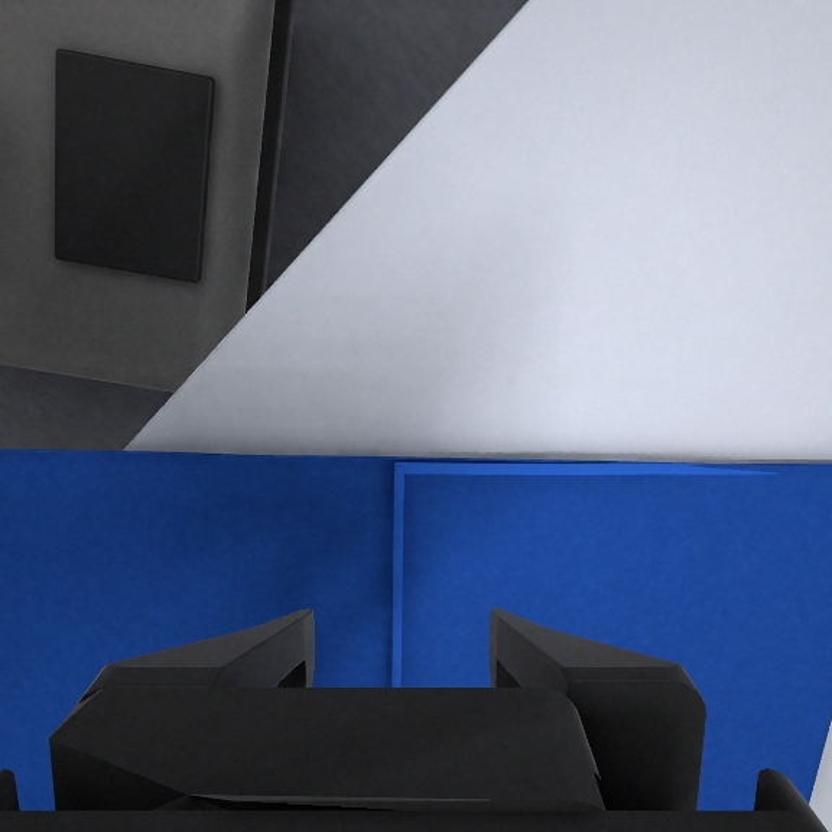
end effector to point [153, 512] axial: 45 mm
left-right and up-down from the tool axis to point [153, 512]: left by 76 mm, up by 15 mm
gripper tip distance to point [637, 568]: 86 mm
